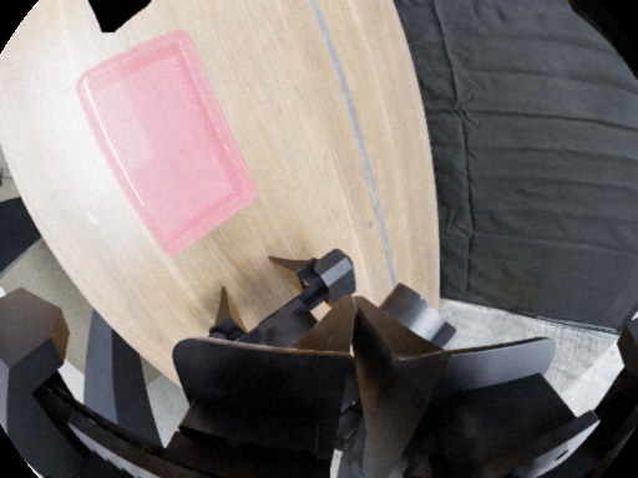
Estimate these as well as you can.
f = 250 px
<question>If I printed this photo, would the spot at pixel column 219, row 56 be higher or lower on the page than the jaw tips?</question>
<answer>Higher</answer>
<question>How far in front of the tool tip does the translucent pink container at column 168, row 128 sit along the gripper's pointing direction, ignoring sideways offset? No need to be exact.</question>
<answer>10 cm</answer>
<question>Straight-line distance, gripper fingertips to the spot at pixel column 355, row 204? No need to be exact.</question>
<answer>36 cm</answer>
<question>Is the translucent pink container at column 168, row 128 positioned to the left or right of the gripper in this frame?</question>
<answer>Left</answer>
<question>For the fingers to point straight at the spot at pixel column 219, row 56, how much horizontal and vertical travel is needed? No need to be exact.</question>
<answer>14 cm to the left and 21 cm up</answer>
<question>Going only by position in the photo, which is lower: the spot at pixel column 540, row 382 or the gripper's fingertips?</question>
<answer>The spot at pixel column 540, row 382</answer>
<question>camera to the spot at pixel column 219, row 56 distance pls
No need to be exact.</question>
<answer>24 cm</answer>
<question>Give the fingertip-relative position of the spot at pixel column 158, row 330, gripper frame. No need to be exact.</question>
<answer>23 cm to the left, 12 cm down and 12 cm forward</answer>
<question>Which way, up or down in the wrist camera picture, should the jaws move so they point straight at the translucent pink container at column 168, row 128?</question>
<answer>Up</answer>
